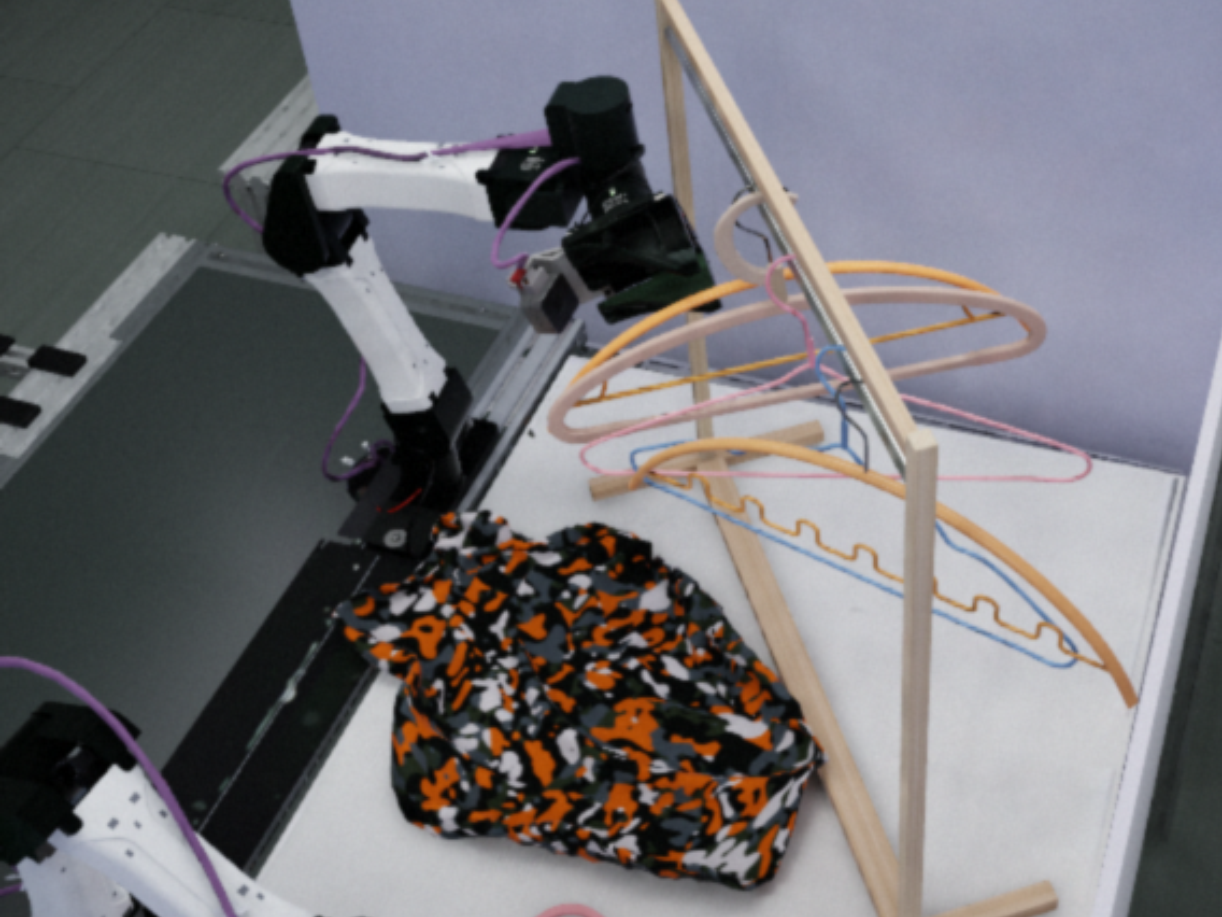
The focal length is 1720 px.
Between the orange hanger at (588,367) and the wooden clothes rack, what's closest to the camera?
the orange hanger

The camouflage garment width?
about 0.45 metres

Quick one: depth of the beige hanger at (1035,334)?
about 1.42 metres

